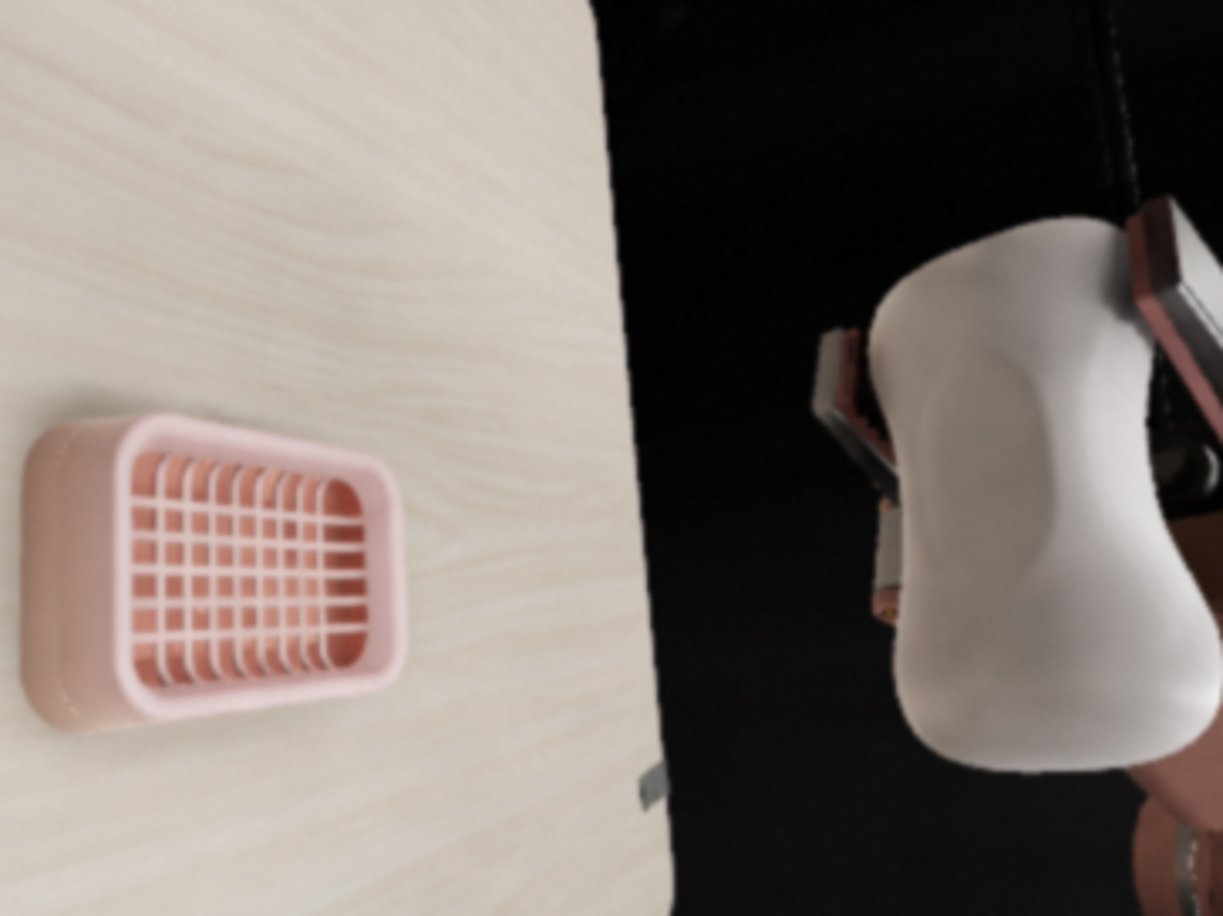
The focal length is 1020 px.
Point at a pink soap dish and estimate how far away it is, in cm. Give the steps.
Pixel: (220, 550)
Opposite edges: (21, 574), (404, 574)
Size in the image = 404 − 21 = 383 px
Actual size ≈ 12.3 cm
Distance = focal length × actual size ÷ size in the image = 1020 × 12.3 ÷ 383 = 32.8 cm
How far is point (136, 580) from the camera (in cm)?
29.5
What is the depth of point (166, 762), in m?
0.299
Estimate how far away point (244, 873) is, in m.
0.321
